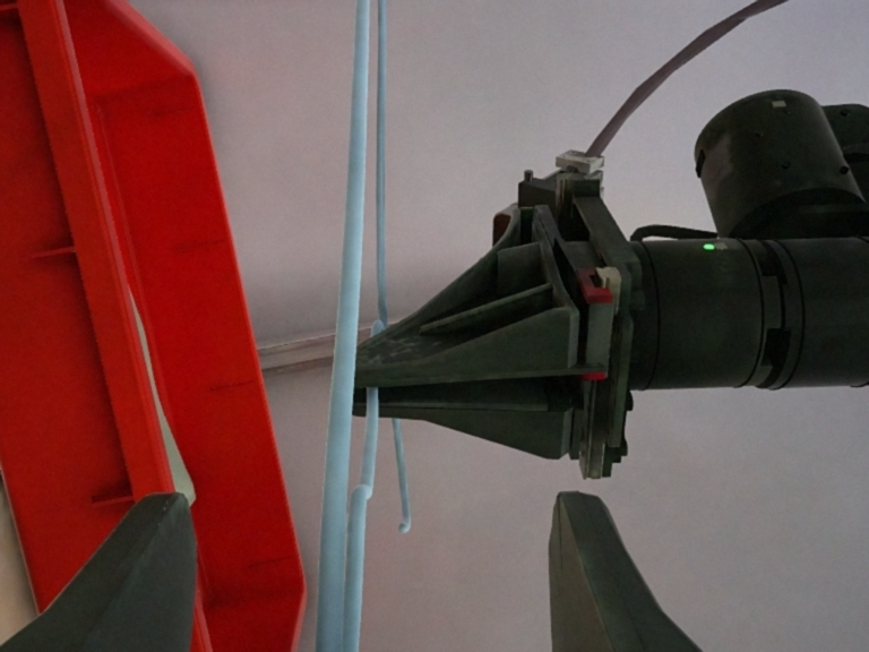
For alignment with the spot at 106,434, is a rightward move of the end effector required?
=> No
What's the move from fingertips to the spot at 354,586, per gripper axis?
=> 7 mm left, 24 mm down, 29 mm forward
How much approach distance remains between the fingertips and the spot at 106,434?
=> 234 mm
I need to line up with the spot at 688,322. How far sideways?
=> 97 mm right
